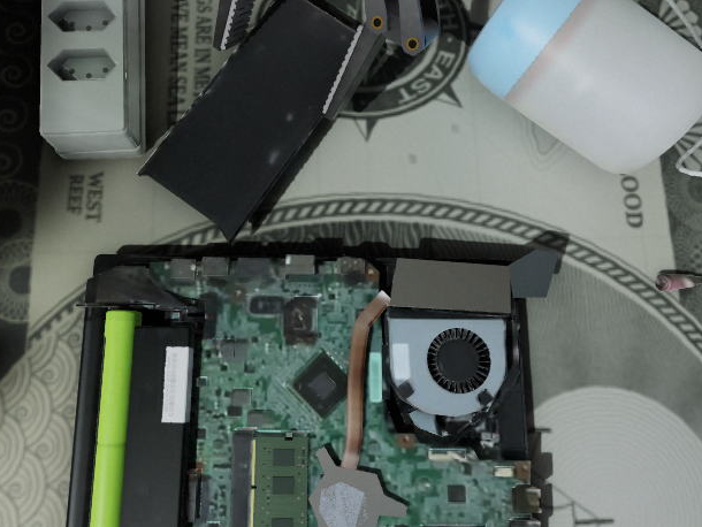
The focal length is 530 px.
<question>How far from the camera would you say the white power strip at <111, 62> is?
A: 30 cm
B: 62 cm</question>
<answer>A</answer>
<question>How far away from the viewer does the flat black panel at <211, 161> sit?
A: 30 cm
B: 56 cm</question>
<answer>A</answer>
<question>what is distance of the laptop battery at <150, 384> to the camera
A: 51 cm
B: 27 cm
C: 188 cm
D: 98 cm</question>
<answer>B</answer>
<question>What's the camera depth reading for the green memory stick at <274, 525>?
A: 26 cm
B: 68 cm
C: 42 cm</question>
<answer>A</answer>
<question>How far off is the surface at <336, 422> from whoever took this picture?
A: 28 cm
B: 61 cm</question>
<answer>A</answer>
<question>Camera distance of the surface at <673, 129>?
A: 55 cm
B: 28 cm</question>
<answer>B</answer>
